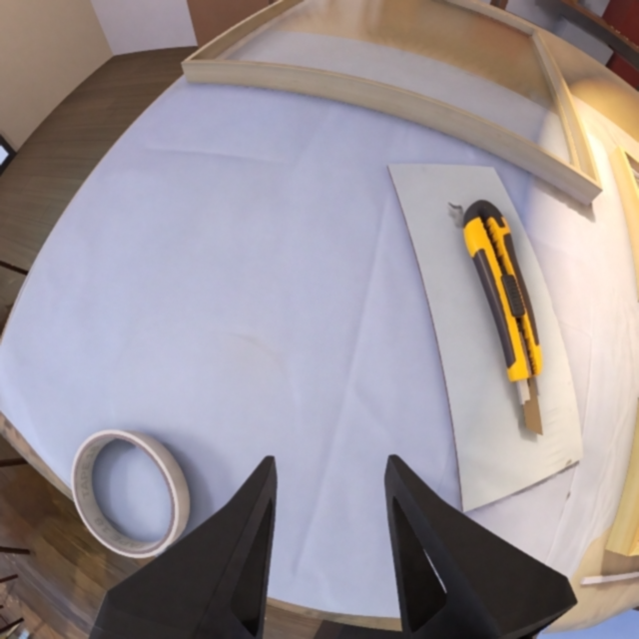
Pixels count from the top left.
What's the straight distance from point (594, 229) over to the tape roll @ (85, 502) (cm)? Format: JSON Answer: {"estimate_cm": 48.3}
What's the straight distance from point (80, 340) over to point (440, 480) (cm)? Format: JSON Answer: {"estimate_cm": 26.1}
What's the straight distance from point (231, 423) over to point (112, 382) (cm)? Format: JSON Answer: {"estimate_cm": 8.9}
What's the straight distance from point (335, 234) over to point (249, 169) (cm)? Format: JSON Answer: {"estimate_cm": 9.3}
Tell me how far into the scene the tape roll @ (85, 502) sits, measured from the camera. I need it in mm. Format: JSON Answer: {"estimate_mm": 141}
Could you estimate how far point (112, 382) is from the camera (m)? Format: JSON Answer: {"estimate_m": 0.178}
